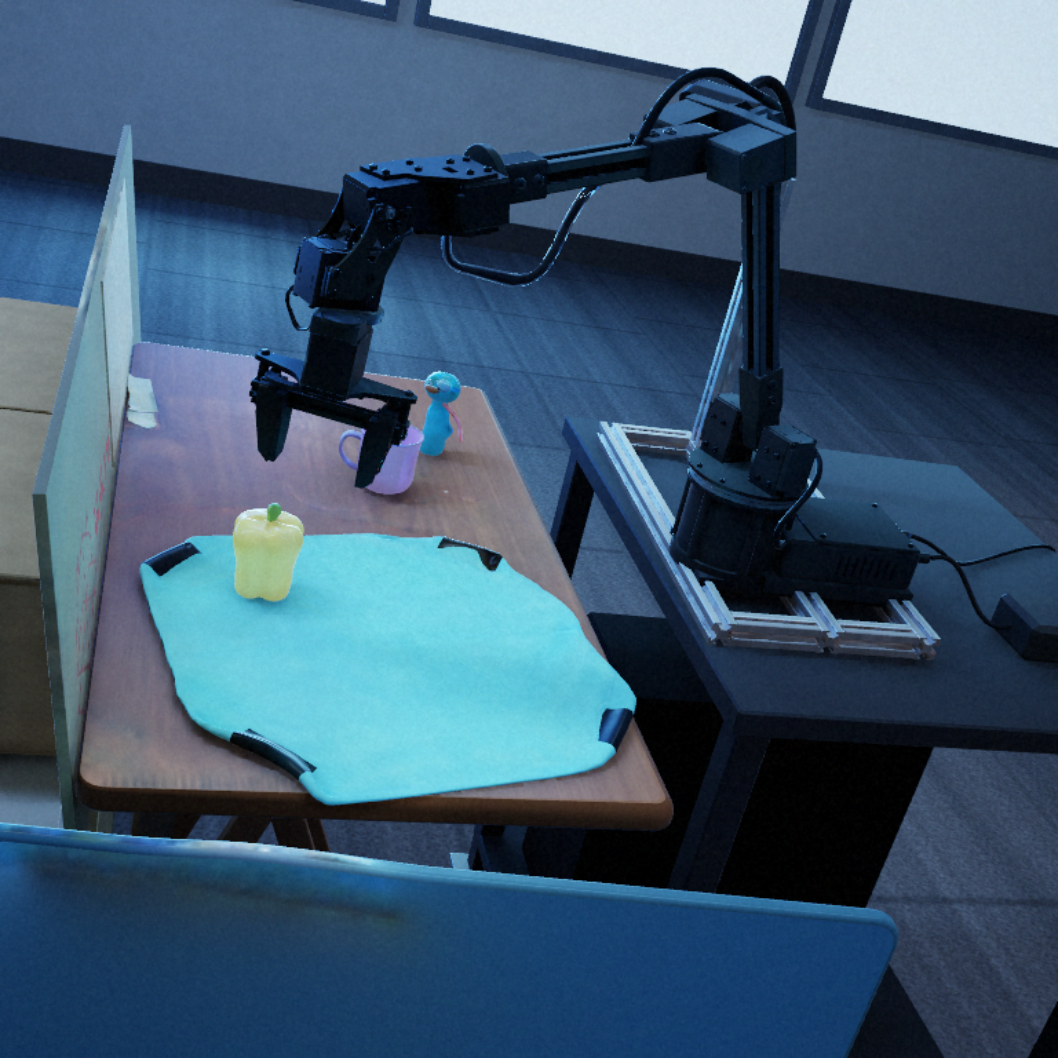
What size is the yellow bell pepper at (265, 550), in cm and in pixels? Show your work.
True size ≈ 6.4 cm
Edges: (259, 596), (273, 503)
Size in the image = sqrt((273 - 259)^2 + (596 - 503)^2) = 94 px
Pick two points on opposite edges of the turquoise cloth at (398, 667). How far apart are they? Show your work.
True size ≈ 29.1 cm
Edges: (172, 671), (610, 664)
Size in the image = sqrt((610 - 172)^2 + (671 - 664)^2) = 438 px
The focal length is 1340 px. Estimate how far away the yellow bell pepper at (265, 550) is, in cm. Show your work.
Depth = focal length * true size / size in the image = 1340 * 6.4 / 94 = 91.2 cm
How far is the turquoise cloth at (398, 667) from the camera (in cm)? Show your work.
Depth = focal length * true size / size in the image = 1340 * 29.1 / 438 = 89.0 cm
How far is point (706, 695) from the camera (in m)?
1.34
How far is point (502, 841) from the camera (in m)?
1.59
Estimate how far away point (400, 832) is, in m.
1.79
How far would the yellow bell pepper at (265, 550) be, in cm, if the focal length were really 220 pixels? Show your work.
Depth = focal length * true size / size in the image = 220 * 6.4 / 94 = 15.0 cm
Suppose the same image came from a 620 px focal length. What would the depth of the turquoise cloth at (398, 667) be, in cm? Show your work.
Depth = focal length * true size / size in the image = 620 * 29.1 / 438 = 41.2 cm
